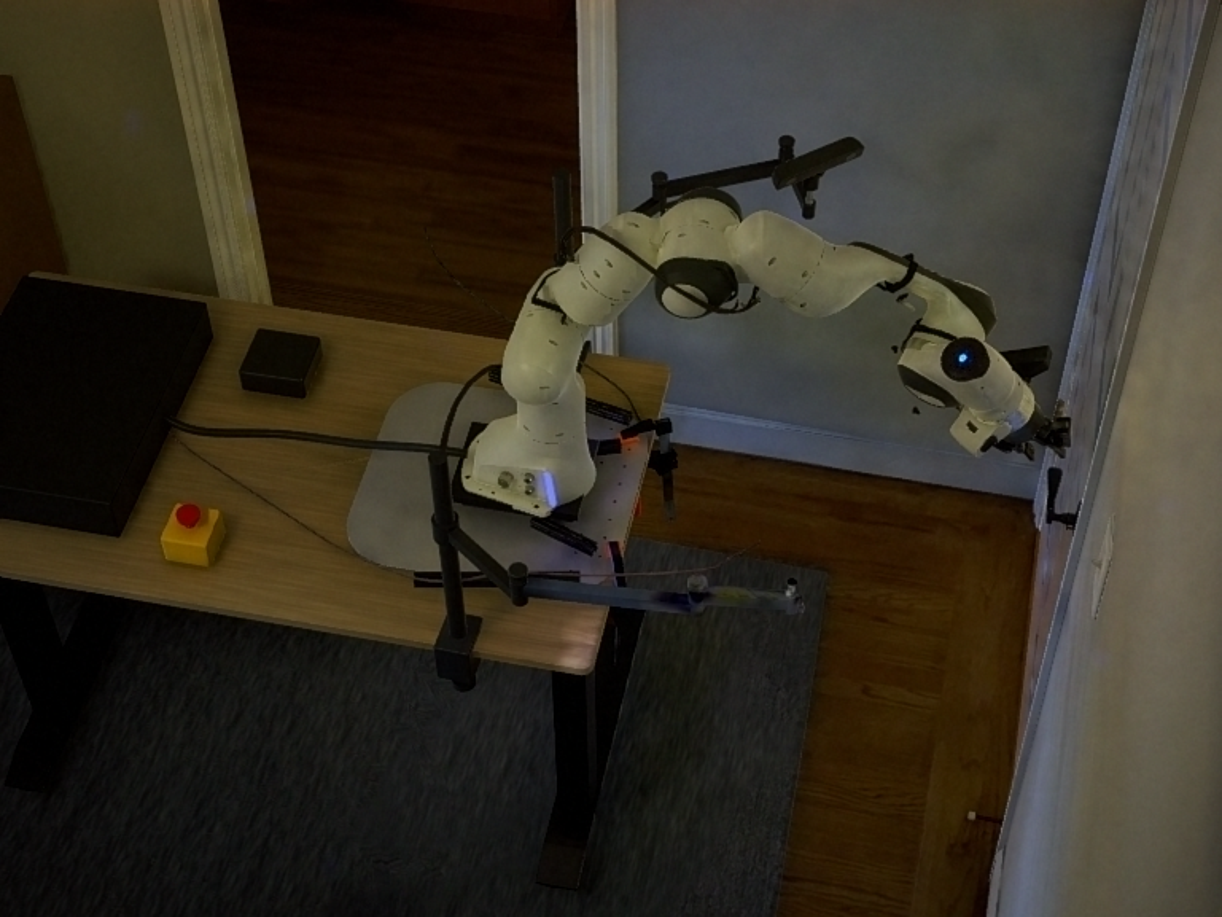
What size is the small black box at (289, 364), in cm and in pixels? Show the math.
Physical span ≈ 12.8 cm
Opposite edges: (245, 357), (317, 369)
Span in pixels = √((317 - 245)² + (369 - 357)²) = 73 px
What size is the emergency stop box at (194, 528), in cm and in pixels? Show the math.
Physical span ≈ 9.6 cm
Opposite edges: (186, 563), (200, 506)
Span in pixels = √((200 - 186)² + (563 - 506)²) = 59 px
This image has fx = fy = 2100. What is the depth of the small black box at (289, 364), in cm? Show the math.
Depth = focal length × physical span / span in pixels = 2100 × 12.8 / 73 = 368.2 cm
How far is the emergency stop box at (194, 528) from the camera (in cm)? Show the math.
Depth = focal length × physical span / span in pixels = 2100 × 9.6 / 59 = 341.7 cm
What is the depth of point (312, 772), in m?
4.120
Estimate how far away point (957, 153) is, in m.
3.914
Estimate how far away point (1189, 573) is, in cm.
191.6
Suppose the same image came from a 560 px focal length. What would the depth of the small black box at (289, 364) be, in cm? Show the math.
Depth = focal length × physical span / span in pixels = 560 × 12.8 / 73 = 98.2 cm
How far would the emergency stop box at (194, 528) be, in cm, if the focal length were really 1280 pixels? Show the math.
Depth = focal length × physical span / span in pixels = 1280 × 9.6 / 59 = 208.3 cm
